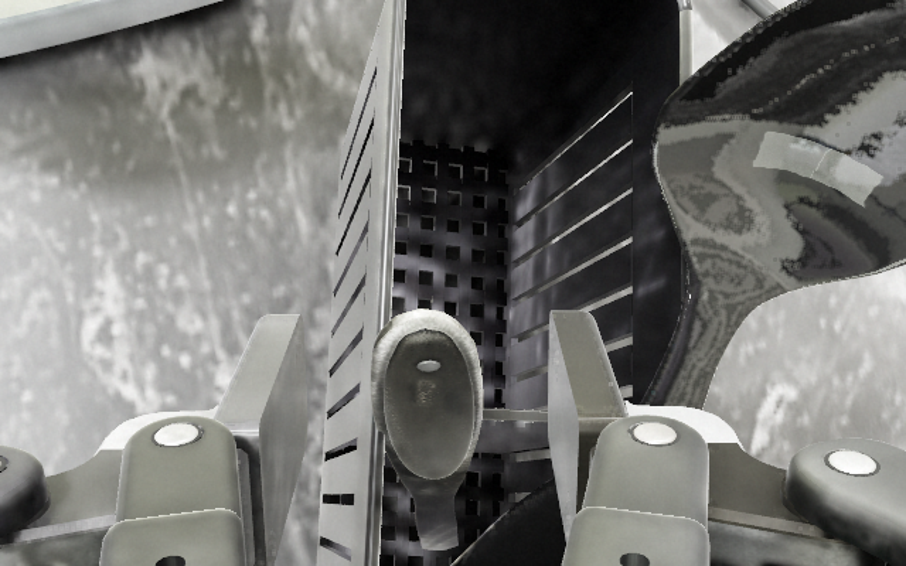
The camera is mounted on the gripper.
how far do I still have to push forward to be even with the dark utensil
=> 14 millimetres
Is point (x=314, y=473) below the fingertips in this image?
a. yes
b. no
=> a. yes
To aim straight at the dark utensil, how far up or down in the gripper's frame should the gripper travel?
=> 19 millimetres down
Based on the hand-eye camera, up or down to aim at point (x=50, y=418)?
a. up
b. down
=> b. down
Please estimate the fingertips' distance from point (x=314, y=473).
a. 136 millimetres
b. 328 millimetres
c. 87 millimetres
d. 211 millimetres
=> a. 136 millimetres
